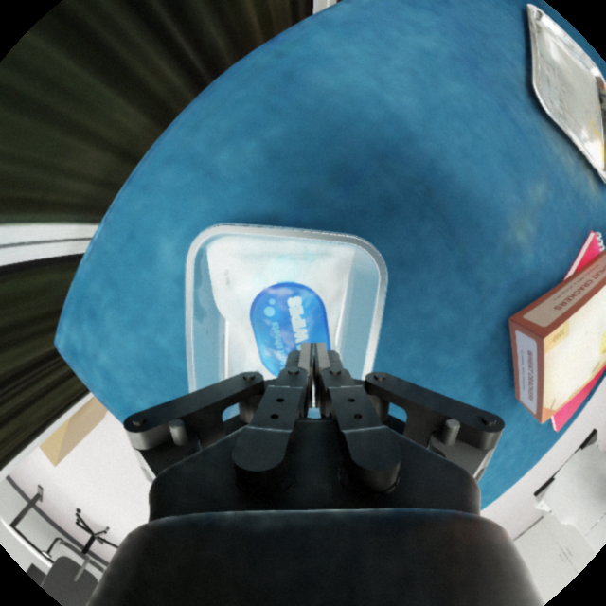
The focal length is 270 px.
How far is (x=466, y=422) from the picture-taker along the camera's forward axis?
67mm

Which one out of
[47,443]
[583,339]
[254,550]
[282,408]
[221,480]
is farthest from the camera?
[47,443]

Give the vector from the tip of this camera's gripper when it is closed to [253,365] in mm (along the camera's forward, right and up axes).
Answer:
(29, -40, -9)

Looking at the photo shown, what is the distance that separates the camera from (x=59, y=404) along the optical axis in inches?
16.07

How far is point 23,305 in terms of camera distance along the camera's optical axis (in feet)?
0.684

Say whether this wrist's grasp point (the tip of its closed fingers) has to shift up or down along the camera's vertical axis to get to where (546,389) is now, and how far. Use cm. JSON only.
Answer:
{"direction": "down", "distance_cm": 3.7}

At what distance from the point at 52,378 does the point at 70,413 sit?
21.2 centimetres

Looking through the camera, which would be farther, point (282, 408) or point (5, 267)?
point (5, 267)

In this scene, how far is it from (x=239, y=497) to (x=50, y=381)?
577mm

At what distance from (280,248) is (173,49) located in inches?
10.59

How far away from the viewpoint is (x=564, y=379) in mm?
143

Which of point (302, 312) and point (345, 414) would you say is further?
point (302, 312)

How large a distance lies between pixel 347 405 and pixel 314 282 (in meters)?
0.090

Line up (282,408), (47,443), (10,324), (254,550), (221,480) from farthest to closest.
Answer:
(47,443)
(10,324)
(282,408)
(221,480)
(254,550)

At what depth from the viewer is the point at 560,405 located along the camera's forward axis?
14.9cm

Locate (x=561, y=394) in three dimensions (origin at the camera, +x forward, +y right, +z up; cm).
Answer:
(14.7, 23.0, -8.1)

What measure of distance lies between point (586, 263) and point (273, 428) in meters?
0.339

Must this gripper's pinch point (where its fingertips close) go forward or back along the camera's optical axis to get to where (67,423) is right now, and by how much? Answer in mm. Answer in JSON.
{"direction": "forward", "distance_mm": 432}

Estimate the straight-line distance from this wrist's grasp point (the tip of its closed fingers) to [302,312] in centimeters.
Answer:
3.1

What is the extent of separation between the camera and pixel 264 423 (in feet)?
0.220

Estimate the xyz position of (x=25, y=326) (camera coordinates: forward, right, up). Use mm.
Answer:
(226, -390, -33)

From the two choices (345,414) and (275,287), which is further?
(275,287)

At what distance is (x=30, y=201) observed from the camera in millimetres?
154

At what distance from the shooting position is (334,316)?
16.7 centimetres

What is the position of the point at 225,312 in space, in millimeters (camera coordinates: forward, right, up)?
(164, -49, -6)

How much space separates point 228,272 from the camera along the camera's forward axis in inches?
6.02

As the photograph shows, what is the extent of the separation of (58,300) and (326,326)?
15.87 inches
